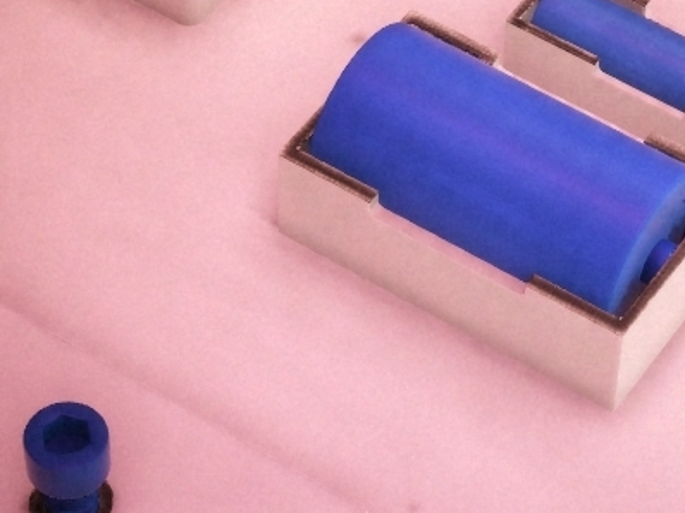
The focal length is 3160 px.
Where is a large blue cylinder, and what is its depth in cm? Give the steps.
Location: (450, 147)
Edges: (334, 85), (669, 256)
Size in the image = √((669 - 334)² + (256 - 85)²) = 376 px
Physical size ≈ 6.1 cm
Depth = focal length × physical size / size in the image = 3160 × 6.1 / 376 = 51.3 cm
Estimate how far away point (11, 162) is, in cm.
53.8
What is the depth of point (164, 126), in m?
0.545
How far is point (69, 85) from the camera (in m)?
0.550
